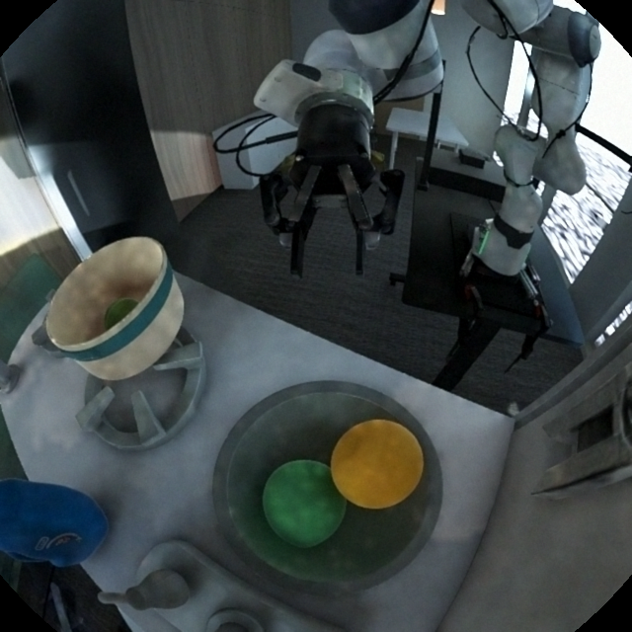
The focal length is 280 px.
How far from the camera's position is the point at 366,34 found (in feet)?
0.566

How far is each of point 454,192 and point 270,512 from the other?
131.3 centimetres

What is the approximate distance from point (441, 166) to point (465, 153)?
0.654ft

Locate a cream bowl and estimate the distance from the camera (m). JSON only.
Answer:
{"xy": [115, 347], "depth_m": 0.158}

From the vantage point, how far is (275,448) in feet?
0.733

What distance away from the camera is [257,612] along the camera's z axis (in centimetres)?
9.9

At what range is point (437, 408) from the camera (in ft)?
0.666

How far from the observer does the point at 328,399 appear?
221 millimetres

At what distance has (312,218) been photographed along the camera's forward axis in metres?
0.260

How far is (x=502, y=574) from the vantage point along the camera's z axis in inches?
3.41

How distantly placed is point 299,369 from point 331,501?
108 millimetres

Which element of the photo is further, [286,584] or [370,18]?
[370,18]

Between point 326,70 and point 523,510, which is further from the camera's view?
point 326,70

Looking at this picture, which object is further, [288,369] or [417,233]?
[417,233]

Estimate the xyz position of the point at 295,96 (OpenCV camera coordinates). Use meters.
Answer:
(-0.020, -0.219, 0.221)

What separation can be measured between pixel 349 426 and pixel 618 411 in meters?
0.204

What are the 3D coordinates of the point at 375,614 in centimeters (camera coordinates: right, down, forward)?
(3.9, 19.6, 10.6)

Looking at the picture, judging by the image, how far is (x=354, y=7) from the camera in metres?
0.140
